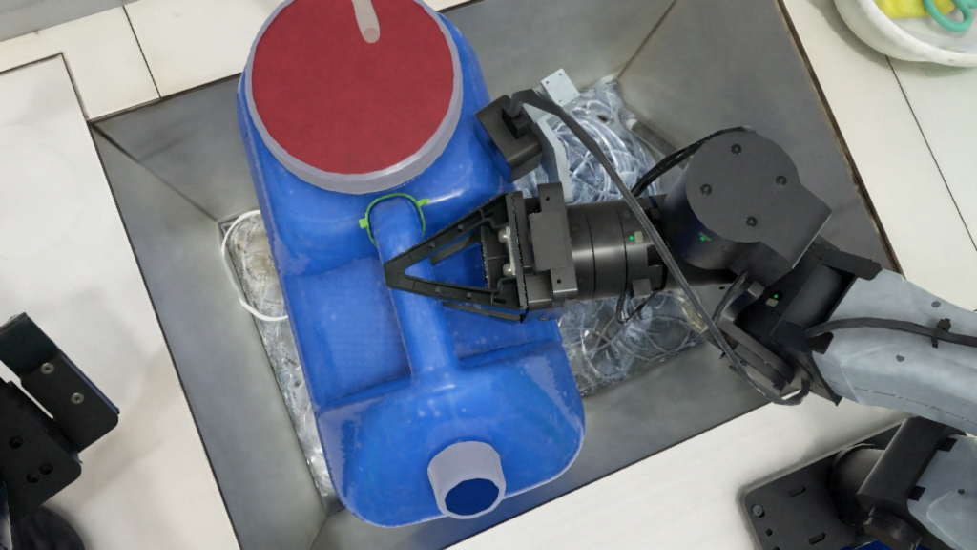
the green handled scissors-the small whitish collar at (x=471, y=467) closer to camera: small whitish collar
